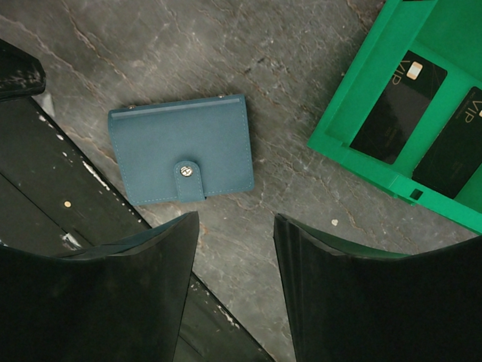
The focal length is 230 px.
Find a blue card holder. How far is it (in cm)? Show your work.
Location: (178, 162)
Opposite edges: (116, 159), (249, 143)
Span in the image = √((249 - 116)² + (159 - 143)²) = 134 px
Physical span ≈ 10.5 cm
Depth = focal length × physical span / span in the image = 230 × 10.5 / 134 = 18.0 cm
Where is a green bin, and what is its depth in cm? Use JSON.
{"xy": [460, 22], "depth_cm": 14.5}
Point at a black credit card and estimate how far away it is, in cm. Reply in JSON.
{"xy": [437, 164], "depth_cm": 21.1}
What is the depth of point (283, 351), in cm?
28.1
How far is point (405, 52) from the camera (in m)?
0.142
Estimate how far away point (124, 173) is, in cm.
18.2
